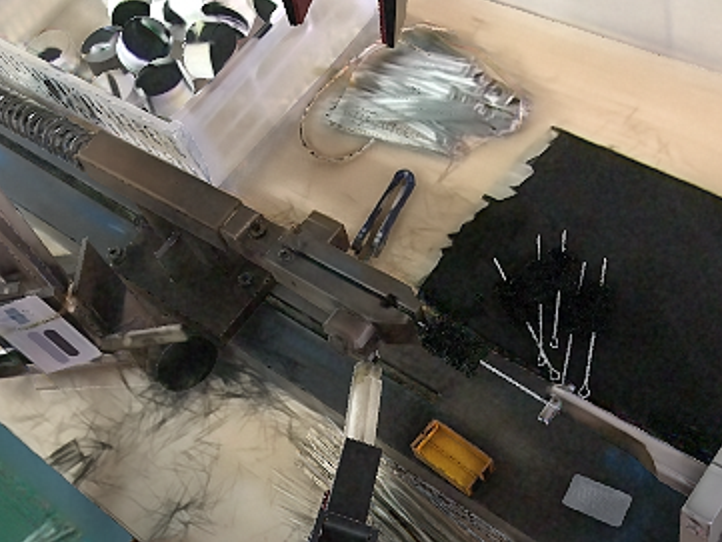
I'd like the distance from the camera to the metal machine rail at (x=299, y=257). 67.8 cm
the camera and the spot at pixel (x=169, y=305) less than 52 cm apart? no
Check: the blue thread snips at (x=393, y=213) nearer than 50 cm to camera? no
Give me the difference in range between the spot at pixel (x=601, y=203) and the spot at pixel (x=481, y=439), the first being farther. 13.4 cm
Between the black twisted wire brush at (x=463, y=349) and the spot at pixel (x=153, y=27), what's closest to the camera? the black twisted wire brush at (x=463, y=349)
